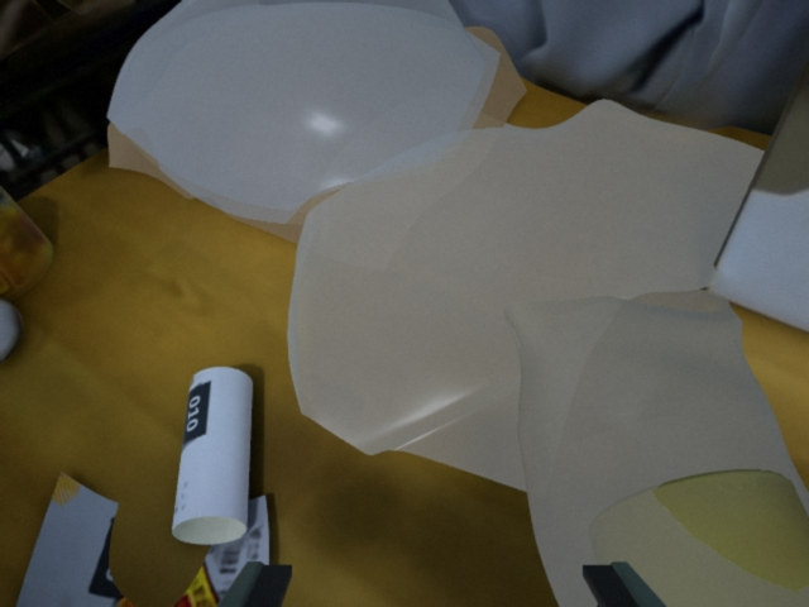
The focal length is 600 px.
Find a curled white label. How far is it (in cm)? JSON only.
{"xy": [209, 471], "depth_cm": 27.3}
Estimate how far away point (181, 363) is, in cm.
35.6
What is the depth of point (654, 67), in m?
0.395
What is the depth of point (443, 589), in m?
0.261
